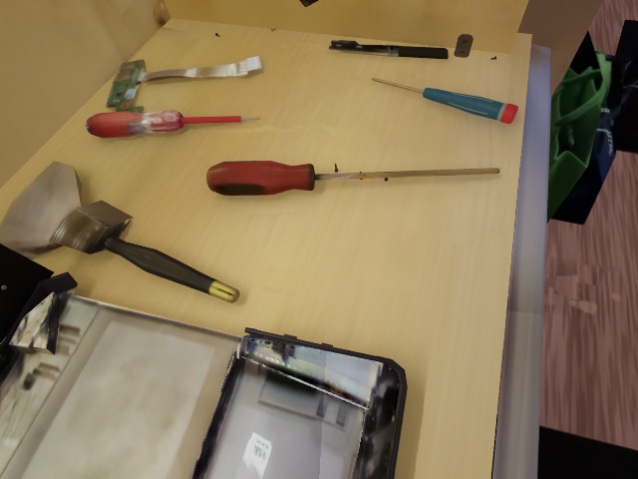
the green board at <123, 93> or the red screwdriver at <117, 124> nearer to camera
The red screwdriver, by the look of it.
Give an estimate of the distance between the small dark angle bracket at <466, 46> and the green board at <123, 93>. Give it in centimetres.
Approximately 36.0 cm.
How much distance separates the camera from pixel <67, 195>, in centimetres?
Its depth is about 29.4 cm.
